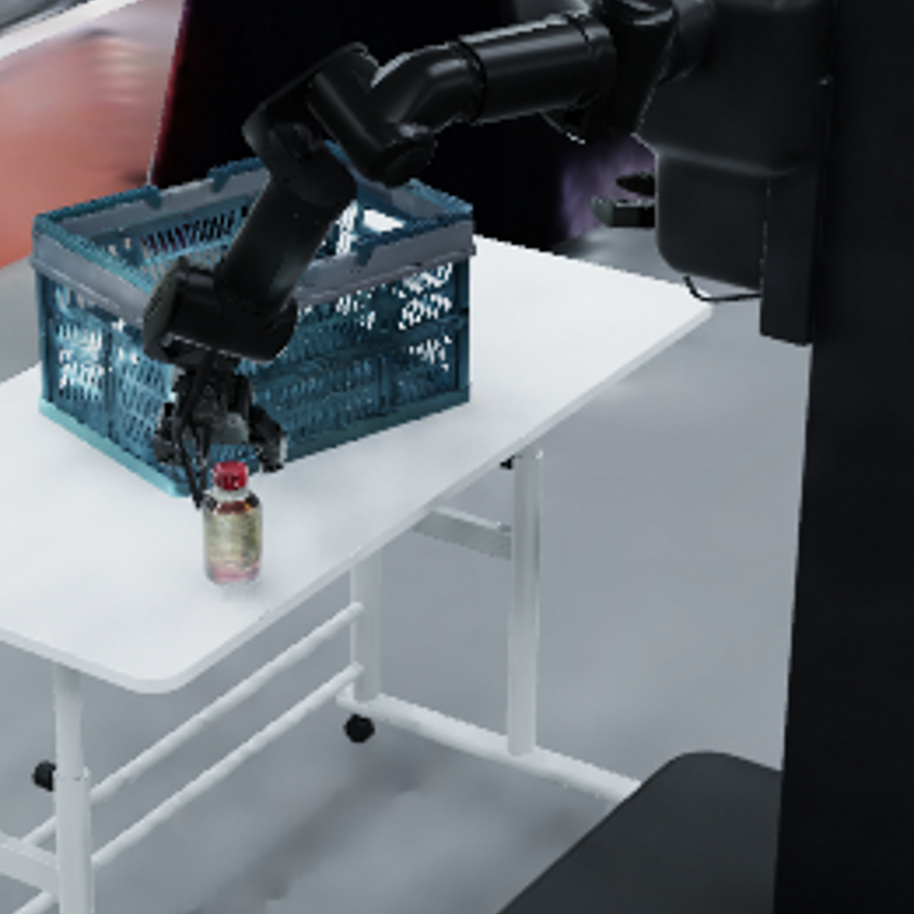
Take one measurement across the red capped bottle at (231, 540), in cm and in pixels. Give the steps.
True size ≈ 10.8 cm
Edge pixels: (231, 490), (231, 587)
Apparent size = 587 - 490 = 97 px
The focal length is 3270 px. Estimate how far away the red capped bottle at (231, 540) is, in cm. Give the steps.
Distance from the camera = focal length × true size / apparent size = 3270 × 10.8 / 97 = 364.1 cm
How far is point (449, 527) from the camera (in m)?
4.467
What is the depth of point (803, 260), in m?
3.338
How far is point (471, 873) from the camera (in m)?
4.401
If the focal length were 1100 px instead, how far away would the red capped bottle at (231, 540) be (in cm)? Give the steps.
Distance from the camera = focal length × true size / apparent size = 1100 × 10.8 / 97 = 122.5 cm
